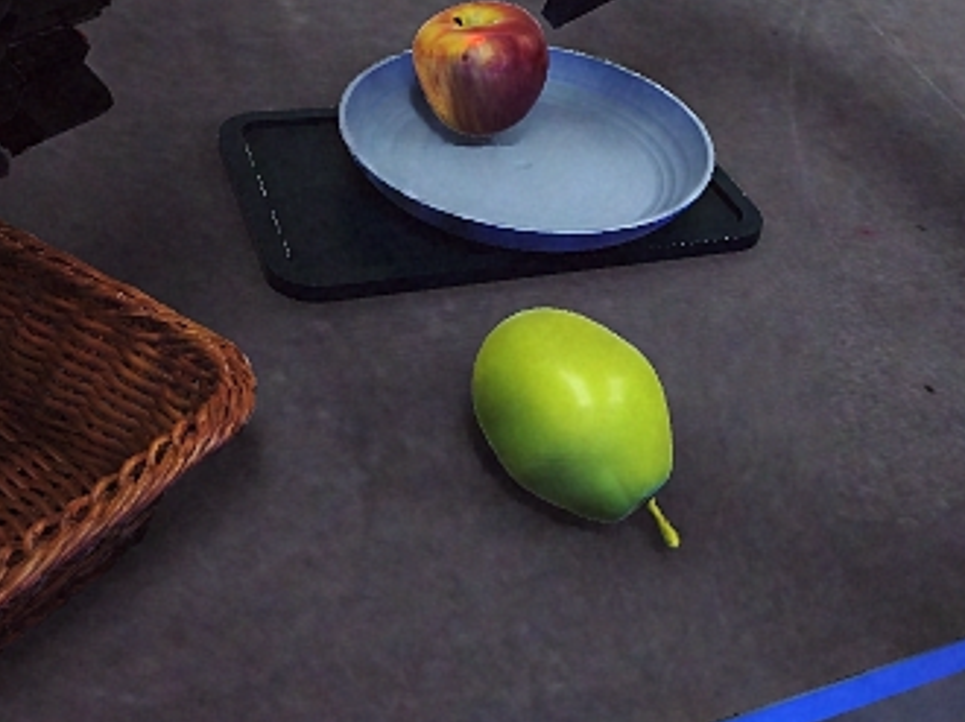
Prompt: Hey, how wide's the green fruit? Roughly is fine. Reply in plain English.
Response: The real-world width of the green fruit is close to 0.08 metres.

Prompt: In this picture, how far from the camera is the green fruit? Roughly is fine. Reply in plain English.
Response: Looking through the camera, the green fruit is about 0.44 metres away.

